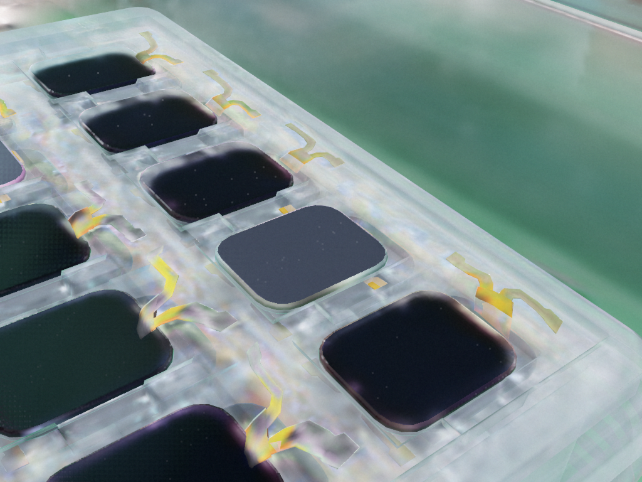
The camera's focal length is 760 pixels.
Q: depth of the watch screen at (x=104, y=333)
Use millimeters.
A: around 191 mm
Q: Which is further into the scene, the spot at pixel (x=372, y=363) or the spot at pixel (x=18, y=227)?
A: the spot at pixel (x=18, y=227)
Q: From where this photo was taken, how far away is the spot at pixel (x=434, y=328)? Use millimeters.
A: around 199 mm
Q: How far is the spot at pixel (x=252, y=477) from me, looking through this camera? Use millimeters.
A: around 160 mm
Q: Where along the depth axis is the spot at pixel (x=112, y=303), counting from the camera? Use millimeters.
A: around 200 mm
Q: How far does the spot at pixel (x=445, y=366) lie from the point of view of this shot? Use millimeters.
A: around 189 mm
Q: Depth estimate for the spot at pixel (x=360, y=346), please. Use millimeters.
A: around 192 mm
